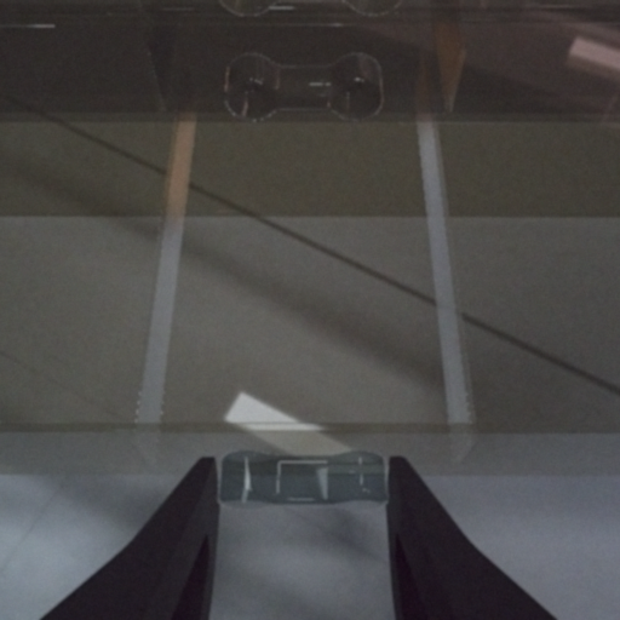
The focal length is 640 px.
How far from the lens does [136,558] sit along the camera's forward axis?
0.297 ft

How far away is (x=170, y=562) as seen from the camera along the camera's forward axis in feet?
0.298

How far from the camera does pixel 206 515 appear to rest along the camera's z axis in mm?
116

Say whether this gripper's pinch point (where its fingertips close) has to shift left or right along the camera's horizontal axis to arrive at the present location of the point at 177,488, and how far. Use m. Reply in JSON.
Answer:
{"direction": "left", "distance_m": 0.022}

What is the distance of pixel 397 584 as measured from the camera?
117 mm

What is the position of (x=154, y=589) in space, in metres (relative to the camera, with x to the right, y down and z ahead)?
(-0.020, 0.036, 0.084)

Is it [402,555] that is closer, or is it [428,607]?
[428,607]

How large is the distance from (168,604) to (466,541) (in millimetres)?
44

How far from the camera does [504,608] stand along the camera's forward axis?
8.0cm

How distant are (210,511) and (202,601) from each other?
0.015 metres

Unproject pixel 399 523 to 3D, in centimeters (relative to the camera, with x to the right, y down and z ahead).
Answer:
(1.6, 3.8, 11.3)

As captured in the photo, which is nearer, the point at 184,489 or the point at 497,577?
the point at 497,577

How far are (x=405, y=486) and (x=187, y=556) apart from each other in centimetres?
3.9

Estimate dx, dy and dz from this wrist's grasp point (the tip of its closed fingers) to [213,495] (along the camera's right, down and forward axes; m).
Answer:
(-0.017, 0.002, -0.006)

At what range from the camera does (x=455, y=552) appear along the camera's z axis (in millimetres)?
92

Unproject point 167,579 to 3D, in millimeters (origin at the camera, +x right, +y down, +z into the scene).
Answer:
(-20, 38, 90)

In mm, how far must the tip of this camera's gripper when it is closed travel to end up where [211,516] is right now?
20

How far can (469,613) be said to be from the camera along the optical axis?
0.079 meters

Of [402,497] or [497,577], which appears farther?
[402,497]

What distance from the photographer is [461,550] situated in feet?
0.304

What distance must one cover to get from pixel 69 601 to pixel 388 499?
67mm

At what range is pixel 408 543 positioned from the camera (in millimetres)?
105
